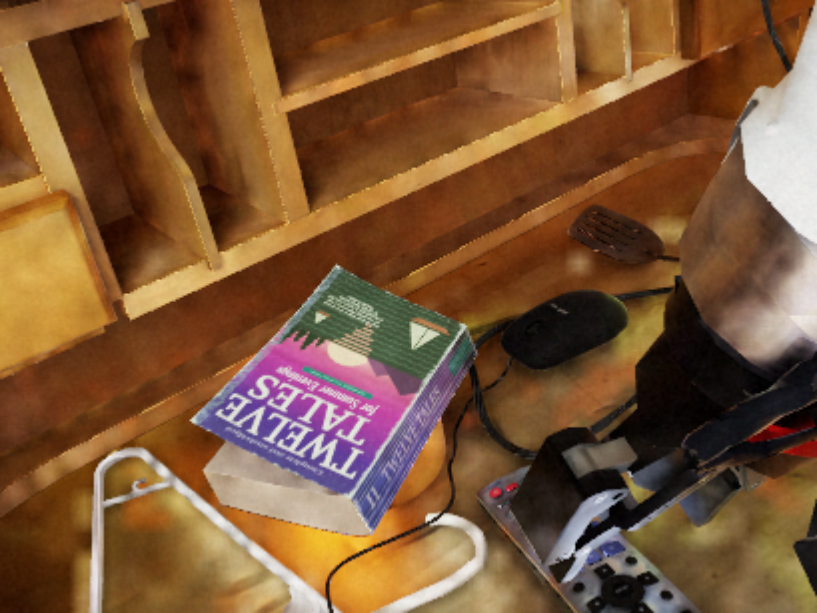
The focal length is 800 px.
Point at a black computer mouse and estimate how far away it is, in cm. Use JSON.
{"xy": [574, 332], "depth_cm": 61.5}
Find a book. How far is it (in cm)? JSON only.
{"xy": [356, 410], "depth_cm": 47.3}
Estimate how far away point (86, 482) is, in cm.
59.8
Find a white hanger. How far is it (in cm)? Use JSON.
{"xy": [308, 602], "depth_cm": 45.4}
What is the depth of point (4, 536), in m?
0.561
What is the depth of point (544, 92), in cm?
68.9
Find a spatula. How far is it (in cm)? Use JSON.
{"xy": [638, 242], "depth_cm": 75.1}
